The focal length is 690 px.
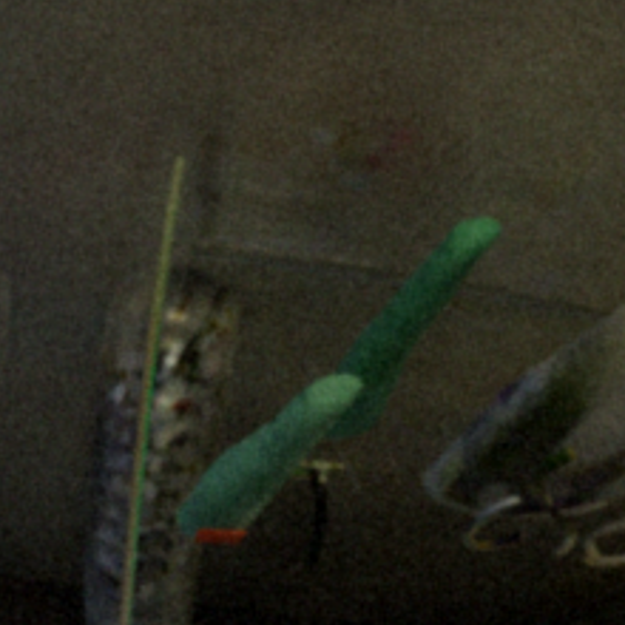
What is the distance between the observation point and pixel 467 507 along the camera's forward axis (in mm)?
421

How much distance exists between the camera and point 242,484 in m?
0.329

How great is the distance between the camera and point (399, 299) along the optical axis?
1.149 ft

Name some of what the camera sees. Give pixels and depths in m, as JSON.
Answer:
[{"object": "green rod", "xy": [274, 458], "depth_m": 0.309}]

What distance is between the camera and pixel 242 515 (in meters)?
0.359

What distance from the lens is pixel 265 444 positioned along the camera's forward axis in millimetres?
309
